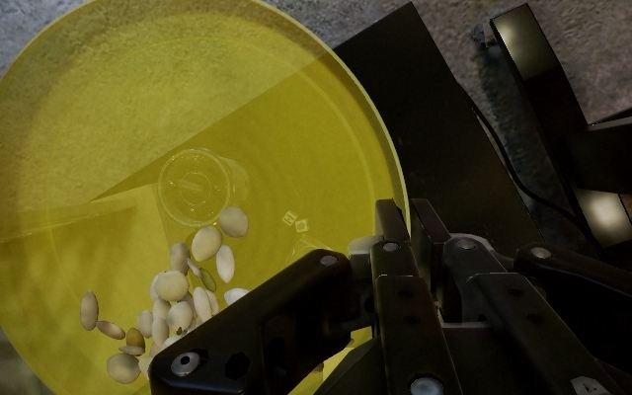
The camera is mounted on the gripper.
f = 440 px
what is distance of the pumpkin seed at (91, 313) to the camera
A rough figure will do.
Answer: 20 centimetres.
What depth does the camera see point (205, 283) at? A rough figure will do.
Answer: 19 centimetres.
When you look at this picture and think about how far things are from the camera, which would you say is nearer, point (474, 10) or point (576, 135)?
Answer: Point (576, 135).
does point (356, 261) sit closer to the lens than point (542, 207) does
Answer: Yep.
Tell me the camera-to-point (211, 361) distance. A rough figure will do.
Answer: 8 centimetres.
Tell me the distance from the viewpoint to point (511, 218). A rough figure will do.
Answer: 59 centimetres.
